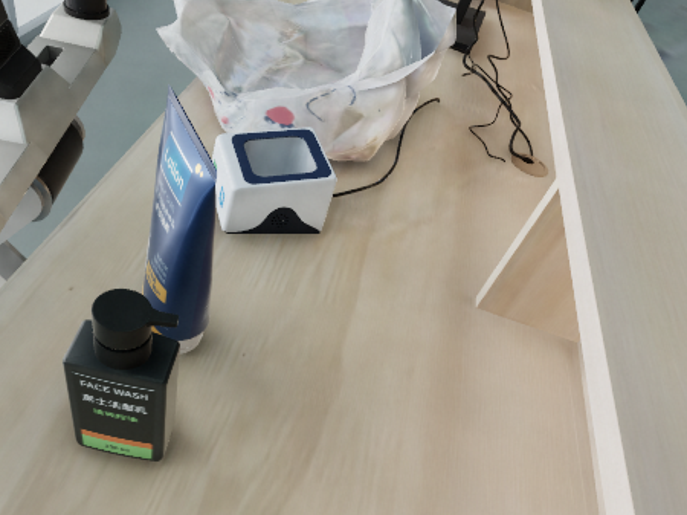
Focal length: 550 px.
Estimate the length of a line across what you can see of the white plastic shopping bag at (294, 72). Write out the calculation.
True span ≈ 30.5 cm
Opposite edges: (198, 77), (439, 66)
Apparent span = sqrt((439 - 198)^2 + (77 - 66)^2) = 241 px
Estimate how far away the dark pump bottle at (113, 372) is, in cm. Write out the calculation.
True span ≈ 6.7 cm
Opposite edges: (64, 369), (178, 377)
Apparent span = sqrt((178 - 64)^2 + (377 - 369)^2) = 114 px
Depth = focal length * true span / apparent span = 550 * 6.7 / 114 = 32.3 cm
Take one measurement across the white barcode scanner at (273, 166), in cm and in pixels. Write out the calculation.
True span ≈ 11.2 cm
Opposite edges: (271, 130), (279, 233)
Apparent span = sqrt((279 - 271)^2 + (233 - 130)^2) = 103 px
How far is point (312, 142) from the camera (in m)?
0.584
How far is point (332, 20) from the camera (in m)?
0.798
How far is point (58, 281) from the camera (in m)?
0.479
